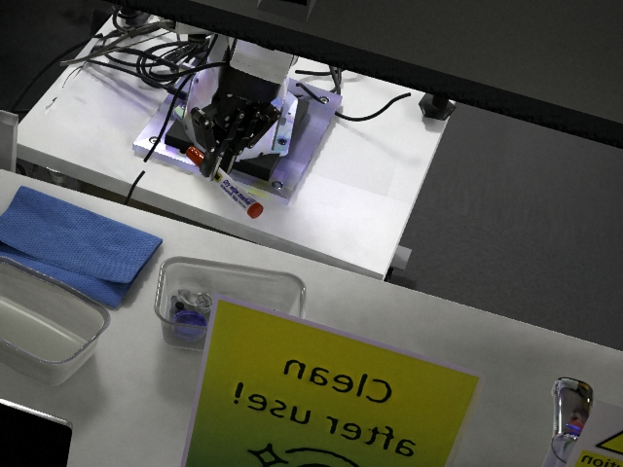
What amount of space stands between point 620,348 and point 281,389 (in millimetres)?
2147

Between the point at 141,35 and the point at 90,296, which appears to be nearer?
the point at 90,296

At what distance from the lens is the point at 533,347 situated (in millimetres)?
1672

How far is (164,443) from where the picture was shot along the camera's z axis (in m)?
1.45

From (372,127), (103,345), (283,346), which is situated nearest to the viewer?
(283,346)

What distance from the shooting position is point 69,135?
2053 millimetres

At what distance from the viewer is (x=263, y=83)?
5.088 ft

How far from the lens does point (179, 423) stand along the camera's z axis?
147.4cm

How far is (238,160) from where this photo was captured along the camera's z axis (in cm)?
204.0

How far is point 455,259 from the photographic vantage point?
319.7cm

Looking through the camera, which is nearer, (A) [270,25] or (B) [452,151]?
(A) [270,25]

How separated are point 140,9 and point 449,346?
87.4 cm

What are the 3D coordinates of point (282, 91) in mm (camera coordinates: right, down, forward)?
(-44, -215, 2053)

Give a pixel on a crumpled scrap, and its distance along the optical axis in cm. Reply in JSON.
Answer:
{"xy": [198, 299], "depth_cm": 160.7}

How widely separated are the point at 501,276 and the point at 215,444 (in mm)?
2142

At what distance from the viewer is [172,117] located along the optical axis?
6.948 ft

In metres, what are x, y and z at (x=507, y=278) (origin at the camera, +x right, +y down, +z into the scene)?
(0.460, 0.106, 3.179)

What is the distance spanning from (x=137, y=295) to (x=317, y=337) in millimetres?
642
